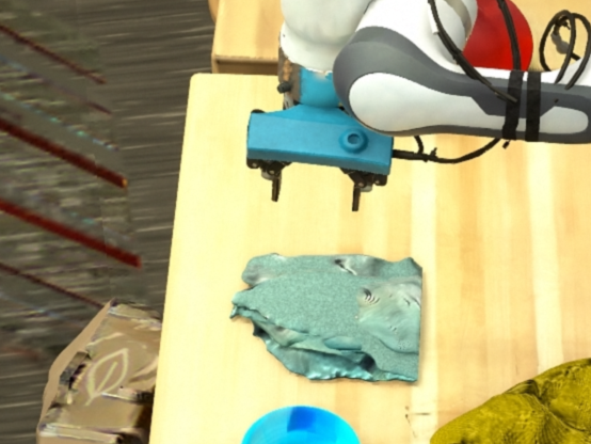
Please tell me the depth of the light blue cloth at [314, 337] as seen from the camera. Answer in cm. 228
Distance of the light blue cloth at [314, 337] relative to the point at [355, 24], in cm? 42
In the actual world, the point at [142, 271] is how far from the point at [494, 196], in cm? 129
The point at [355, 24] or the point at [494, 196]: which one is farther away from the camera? point at [494, 196]
